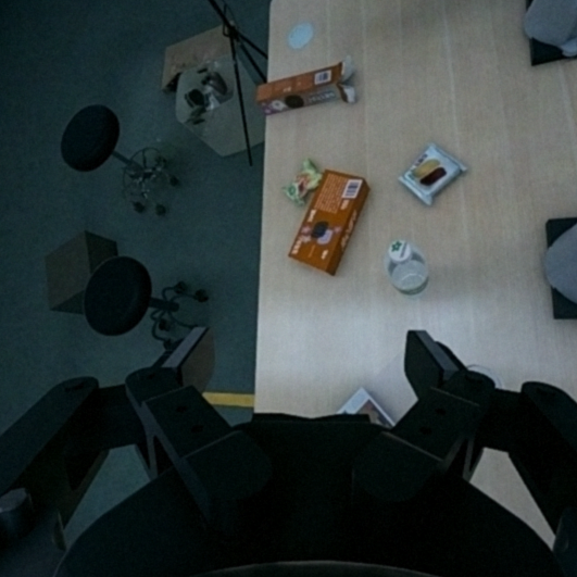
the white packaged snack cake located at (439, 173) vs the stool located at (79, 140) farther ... The stool.
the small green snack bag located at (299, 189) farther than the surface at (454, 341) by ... 178 mm.
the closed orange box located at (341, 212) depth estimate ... 683 mm.
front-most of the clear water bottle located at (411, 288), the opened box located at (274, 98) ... The clear water bottle.
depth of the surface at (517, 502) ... 511 mm.
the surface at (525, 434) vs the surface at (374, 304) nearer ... The surface at (525, 434).
